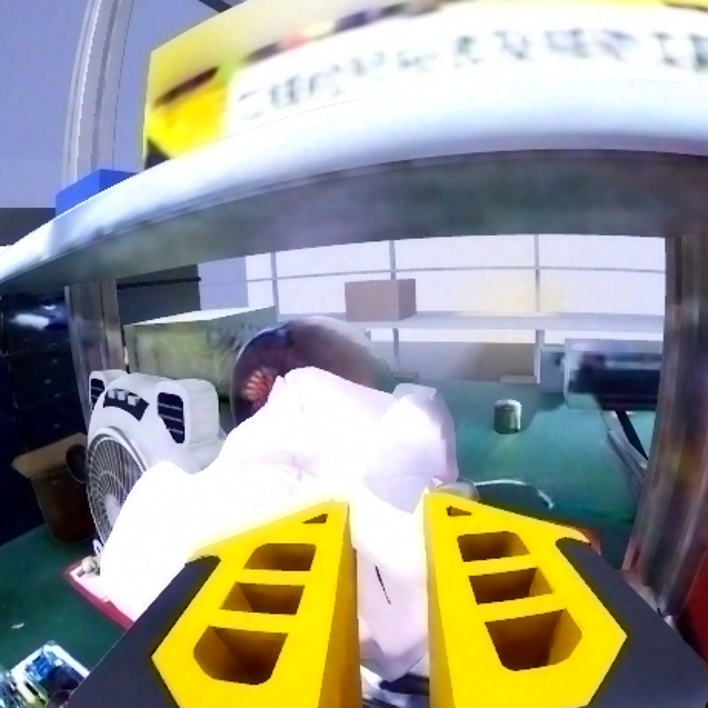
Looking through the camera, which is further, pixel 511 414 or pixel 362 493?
pixel 511 414

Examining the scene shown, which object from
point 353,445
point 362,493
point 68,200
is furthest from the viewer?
point 68,200

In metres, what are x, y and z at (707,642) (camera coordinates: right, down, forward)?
(0.274, 0.229, 0.182)

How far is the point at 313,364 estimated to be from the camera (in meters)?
0.467

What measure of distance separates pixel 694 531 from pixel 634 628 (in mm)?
344

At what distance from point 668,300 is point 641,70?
27.1 cm

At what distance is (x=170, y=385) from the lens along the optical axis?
0.306 metres

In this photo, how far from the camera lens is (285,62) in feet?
0.393

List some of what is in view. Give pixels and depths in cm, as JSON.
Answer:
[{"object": "grey post", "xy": [661, 562], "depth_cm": 25.4}]

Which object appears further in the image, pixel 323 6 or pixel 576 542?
pixel 323 6

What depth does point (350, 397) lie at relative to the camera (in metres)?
0.127

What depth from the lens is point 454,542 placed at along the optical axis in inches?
2.39

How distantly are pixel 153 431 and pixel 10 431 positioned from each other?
2.114 feet

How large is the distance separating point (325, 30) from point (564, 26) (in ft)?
0.254

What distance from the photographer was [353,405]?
0.409 feet

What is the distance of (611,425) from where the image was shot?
0.728m

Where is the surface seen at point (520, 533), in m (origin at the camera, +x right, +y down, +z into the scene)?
(0.027, 0.030, 0.060)

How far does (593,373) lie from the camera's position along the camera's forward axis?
0.812 m
